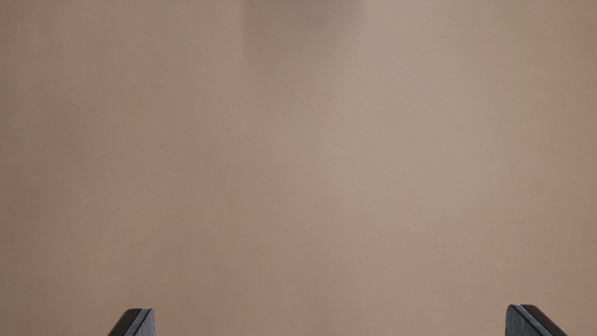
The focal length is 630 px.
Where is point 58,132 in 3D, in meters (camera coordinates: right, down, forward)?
(-0.137, -0.020, 0.358)

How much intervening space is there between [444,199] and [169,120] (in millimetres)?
160

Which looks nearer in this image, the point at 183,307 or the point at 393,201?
the point at 183,307

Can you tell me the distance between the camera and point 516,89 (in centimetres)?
36.2

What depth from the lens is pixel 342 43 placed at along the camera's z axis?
1.240ft

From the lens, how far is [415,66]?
370 mm

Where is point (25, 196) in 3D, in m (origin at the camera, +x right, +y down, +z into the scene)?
(-0.150, 0.015, 0.342)

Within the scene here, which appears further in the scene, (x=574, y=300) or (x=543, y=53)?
(x=543, y=53)

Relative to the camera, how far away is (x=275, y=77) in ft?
1.21

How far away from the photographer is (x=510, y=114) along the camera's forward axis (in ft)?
1.17

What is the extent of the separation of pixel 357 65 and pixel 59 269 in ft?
0.66

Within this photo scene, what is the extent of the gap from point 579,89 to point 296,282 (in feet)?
0.65

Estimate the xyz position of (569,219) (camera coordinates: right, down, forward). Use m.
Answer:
(0.142, 0.027, 0.329)

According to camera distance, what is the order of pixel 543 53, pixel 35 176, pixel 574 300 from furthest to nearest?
pixel 543 53
pixel 35 176
pixel 574 300

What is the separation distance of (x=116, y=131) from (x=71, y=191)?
42 millimetres

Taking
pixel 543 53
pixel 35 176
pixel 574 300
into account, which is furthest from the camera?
pixel 543 53

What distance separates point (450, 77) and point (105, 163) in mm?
204

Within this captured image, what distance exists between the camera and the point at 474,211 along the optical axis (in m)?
0.33

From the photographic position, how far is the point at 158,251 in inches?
12.88

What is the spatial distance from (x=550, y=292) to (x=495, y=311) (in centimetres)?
3.0

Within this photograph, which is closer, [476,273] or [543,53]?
[476,273]

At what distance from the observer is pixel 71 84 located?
0.37 metres

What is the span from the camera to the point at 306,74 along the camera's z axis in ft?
1.21
